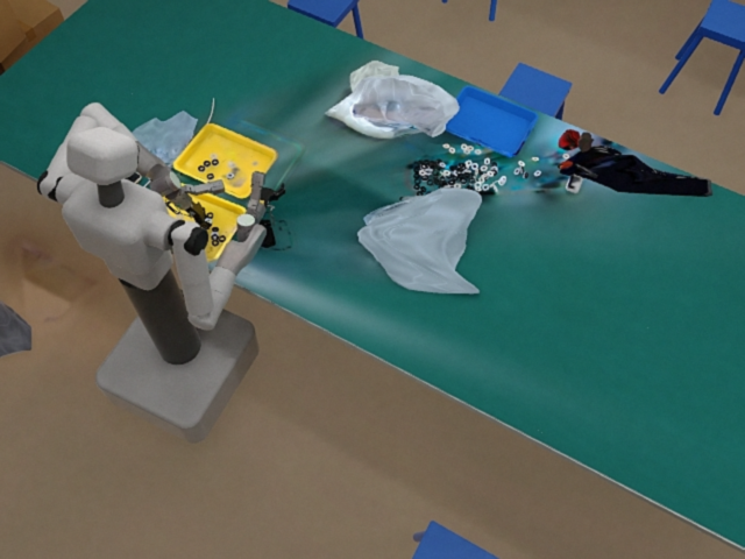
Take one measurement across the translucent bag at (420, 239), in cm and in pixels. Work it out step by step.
Real span ≈ 39.2 cm
Edge pixels: (358, 238), (465, 240)
Span in the image = √((465 − 358)² + (240 − 238)²) = 107 px
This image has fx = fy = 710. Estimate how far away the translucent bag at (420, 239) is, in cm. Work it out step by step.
Distance from the camera = focal length × real span / span in the image = 710 × 39.2 / 107 = 260.1 cm
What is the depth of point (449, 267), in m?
2.50
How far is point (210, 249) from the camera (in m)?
2.56
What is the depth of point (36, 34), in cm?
363.8
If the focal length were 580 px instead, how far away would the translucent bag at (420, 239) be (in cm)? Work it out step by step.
Distance from the camera = focal length × real span / span in the image = 580 × 39.2 / 107 = 212.5 cm
